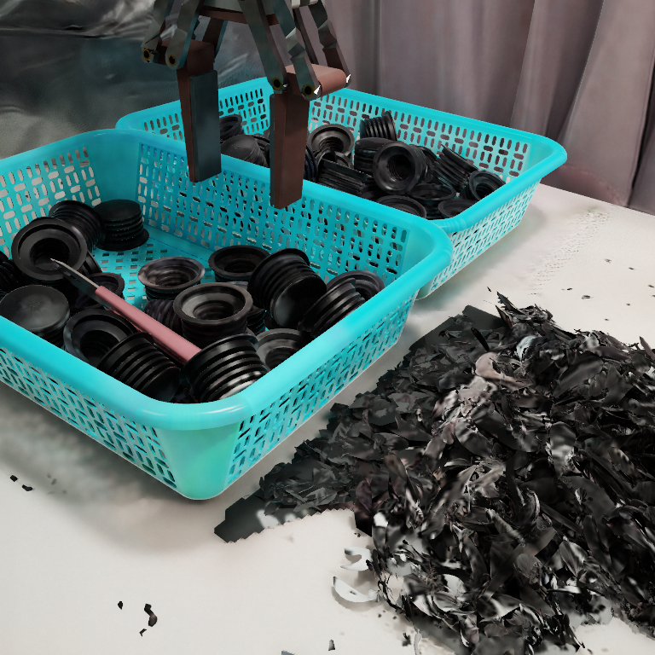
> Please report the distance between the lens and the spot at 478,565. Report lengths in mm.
about 296 mm
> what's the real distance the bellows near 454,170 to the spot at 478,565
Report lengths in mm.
about 348 mm
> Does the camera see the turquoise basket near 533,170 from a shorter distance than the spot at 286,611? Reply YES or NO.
NO
